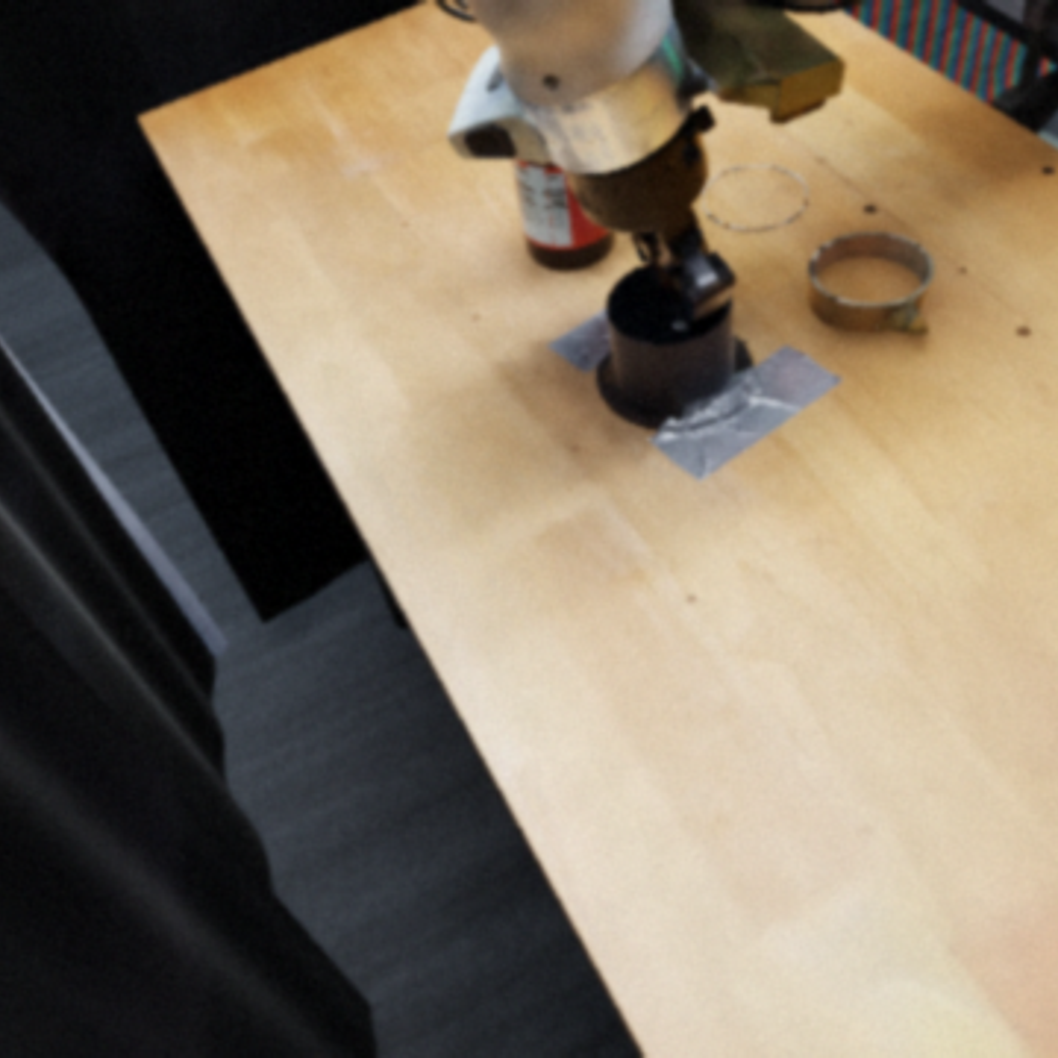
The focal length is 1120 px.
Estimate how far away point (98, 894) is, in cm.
68.0
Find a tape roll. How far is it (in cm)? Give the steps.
Location: (862, 318)
Edge pixels: (808, 279), (931, 285)
Apparent span = sqrt((931 - 808)^2 + (285 - 279)^2) = 123 px
Physical span ≈ 8.5 cm
Depth = focal length * physical span / apparent span = 1120 * 8.5 / 123 = 77.4 cm
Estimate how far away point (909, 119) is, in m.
0.886
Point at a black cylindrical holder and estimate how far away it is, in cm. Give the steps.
Location: (636, 374)
Edge pixels: (608, 333), (731, 377)
Apparent span = sqrt((731 - 608)^2 + (377 - 333)^2) = 131 px
Physical span ≈ 8.5 cm
Depth = focal length * physical span / apparent span = 1120 * 8.5 / 131 = 72.7 cm
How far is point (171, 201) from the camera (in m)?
1.163
